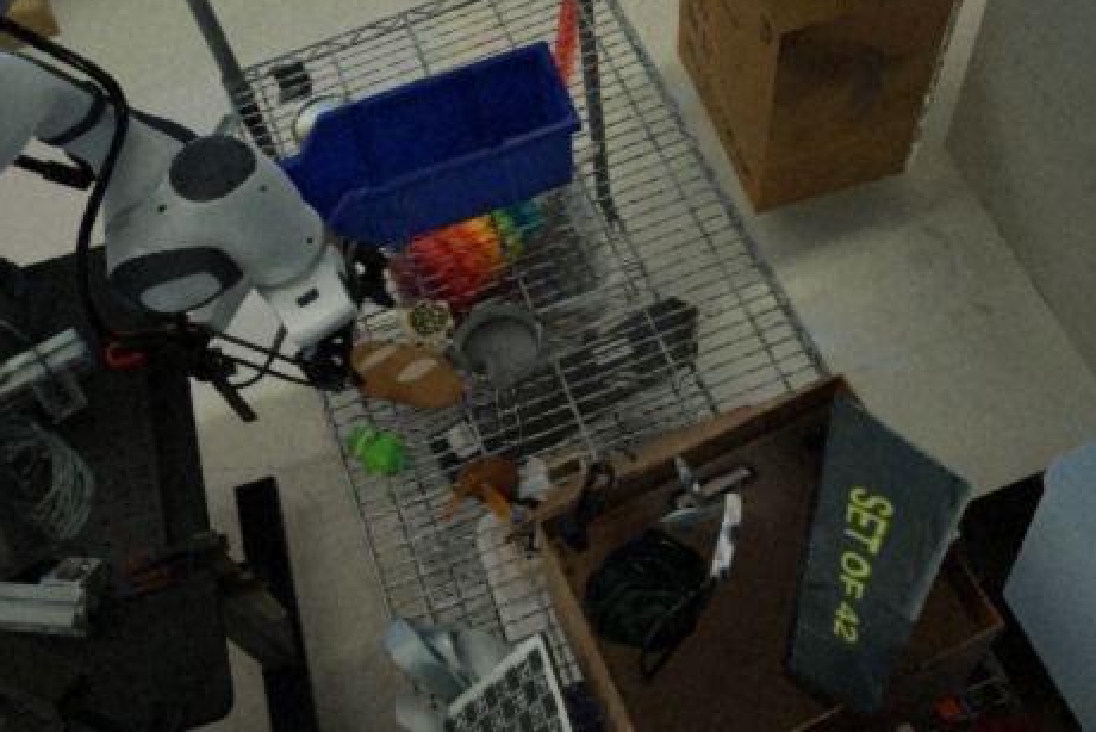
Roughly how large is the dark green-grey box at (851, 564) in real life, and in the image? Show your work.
True span ≈ 22.2 cm
Edge pixels: (798, 686), (906, 439)
Span in the image = √((906 - 798)² + (686 - 439)²) = 270 px
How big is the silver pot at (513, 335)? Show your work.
True span ≈ 9.9 cm
Edge pixels: (452, 344), (540, 344)
Span in the image = 540 - 452 = 88 px
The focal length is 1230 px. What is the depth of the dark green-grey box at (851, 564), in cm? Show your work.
Distance from the camera = focal length · true span / span in the image = 1230 · 22.2 / 270 = 101.1 cm
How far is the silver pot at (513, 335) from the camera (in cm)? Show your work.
Distance from the camera = focal length · true span / span in the image = 1230 · 9.9 / 88 = 138.4 cm
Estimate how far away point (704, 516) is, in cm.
104.8
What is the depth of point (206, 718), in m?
1.20
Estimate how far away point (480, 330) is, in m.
1.41
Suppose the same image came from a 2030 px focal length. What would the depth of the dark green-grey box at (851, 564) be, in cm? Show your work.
Distance from the camera = focal length · true span / span in the image = 2030 · 22.2 / 270 = 166.9 cm
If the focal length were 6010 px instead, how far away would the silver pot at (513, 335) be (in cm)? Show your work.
Distance from the camera = focal length · true span / span in the image = 6010 · 9.9 / 88 = 676.1 cm
